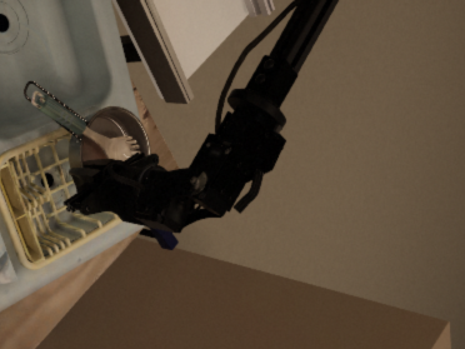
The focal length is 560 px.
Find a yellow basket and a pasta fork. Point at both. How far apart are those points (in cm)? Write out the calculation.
Yellow basket: at (30, 248), depth ≈ 63.5 cm
Pasta fork: at (119, 148), depth ≈ 60.9 cm
Gap across the image ≈ 15.0 cm
Depth gap = 63.5 - 60.9 = 2.6 cm
Total distance = √(gap across the image² + depth gap²) = √(15.0² + 2.6²) = 15.2 cm
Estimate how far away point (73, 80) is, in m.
0.671
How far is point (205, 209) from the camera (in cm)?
47.2
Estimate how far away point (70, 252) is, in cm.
64.6
